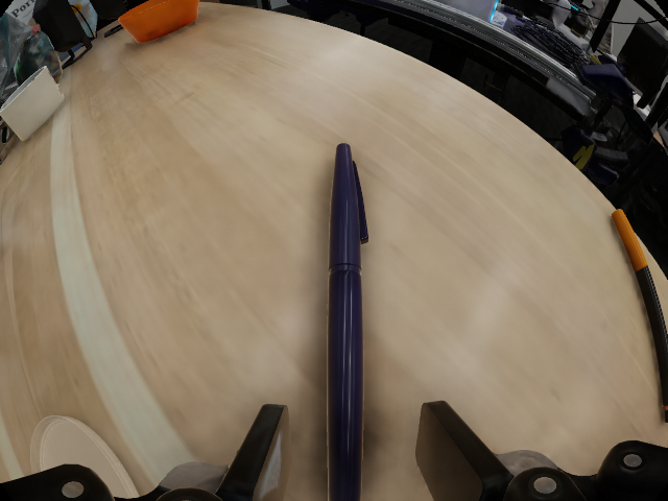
The distance from the camera to the white cup seen at (48, 111) is 17 cm.
The distance from the camera to the orange bowl seen at (162, 17) is 21 cm.
The distance from the camera to the surface at (259, 47) is 19 cm.
The distance from the camera to the dark marker seen at (348, 366) is 8 cm.
The distance from the camera to the surface at (550, 185) is 13 cm.
